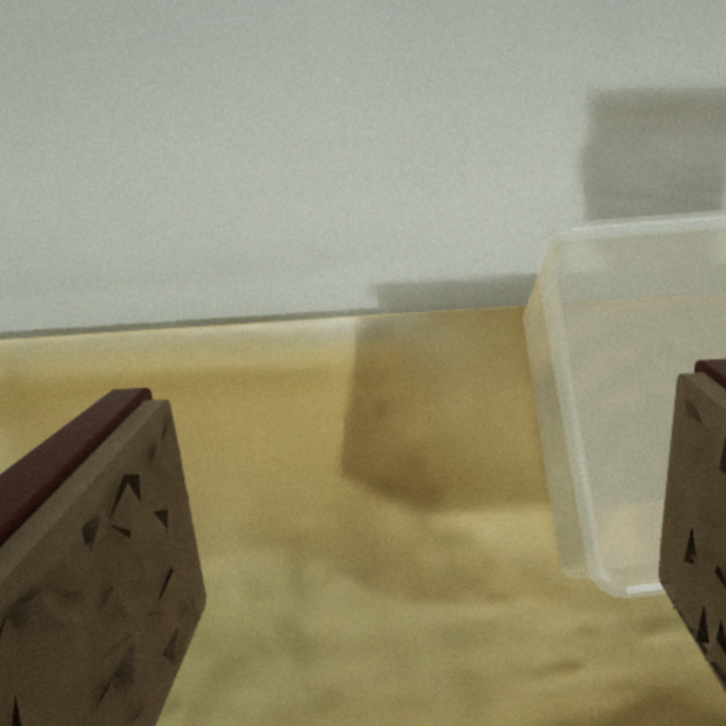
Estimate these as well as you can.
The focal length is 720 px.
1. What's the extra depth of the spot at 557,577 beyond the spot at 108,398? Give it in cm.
10.8 centimetres
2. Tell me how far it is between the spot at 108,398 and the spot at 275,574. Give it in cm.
12.0 centimetres
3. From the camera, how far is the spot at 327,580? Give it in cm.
17.4 centimetres
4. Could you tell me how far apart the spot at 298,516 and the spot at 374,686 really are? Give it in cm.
4.5 centimetres
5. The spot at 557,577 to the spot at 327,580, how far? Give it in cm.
5.8 centimetres
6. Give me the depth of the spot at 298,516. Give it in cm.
17.9 centimetres
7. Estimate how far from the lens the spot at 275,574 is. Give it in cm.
17.4 centimetres
